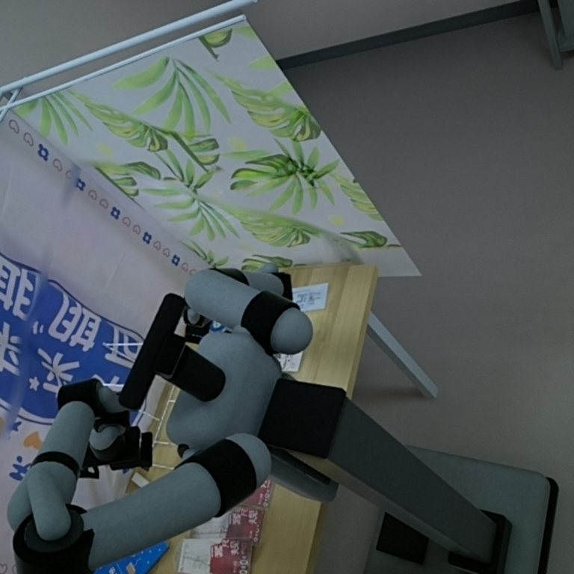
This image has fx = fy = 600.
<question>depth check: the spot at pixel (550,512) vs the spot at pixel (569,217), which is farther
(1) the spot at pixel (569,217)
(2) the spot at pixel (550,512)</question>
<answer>1</answer>
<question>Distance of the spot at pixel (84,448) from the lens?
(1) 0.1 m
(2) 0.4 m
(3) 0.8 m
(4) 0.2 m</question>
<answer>3</answer>
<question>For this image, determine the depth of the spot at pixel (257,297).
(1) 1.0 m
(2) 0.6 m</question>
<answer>1</answer>
